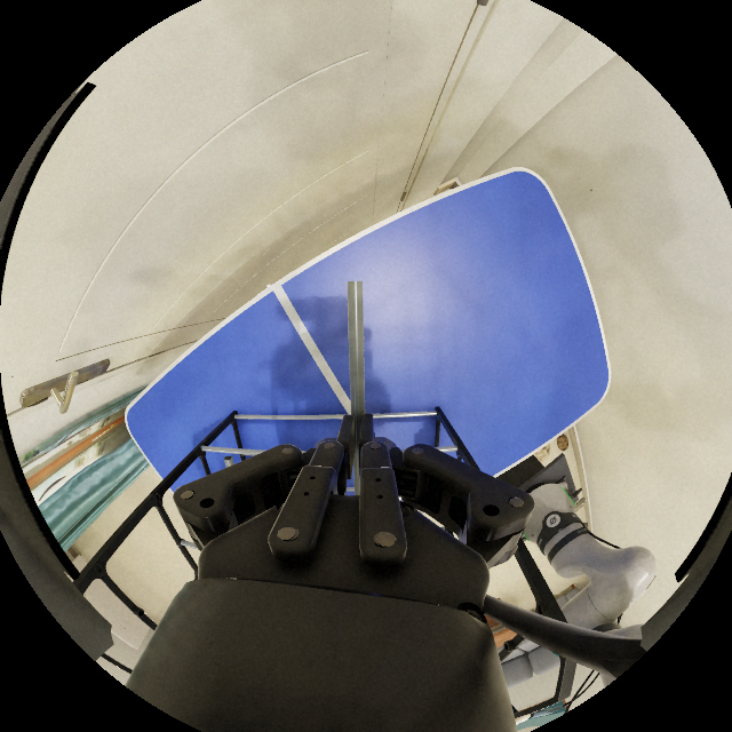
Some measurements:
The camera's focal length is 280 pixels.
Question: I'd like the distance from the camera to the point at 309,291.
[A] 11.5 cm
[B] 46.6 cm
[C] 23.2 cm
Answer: [B]

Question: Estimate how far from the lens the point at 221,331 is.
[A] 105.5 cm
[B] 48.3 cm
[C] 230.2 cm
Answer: [B]

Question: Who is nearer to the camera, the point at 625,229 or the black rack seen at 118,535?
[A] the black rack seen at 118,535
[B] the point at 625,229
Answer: [A]

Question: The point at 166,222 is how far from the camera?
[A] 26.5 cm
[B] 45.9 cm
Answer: [A]

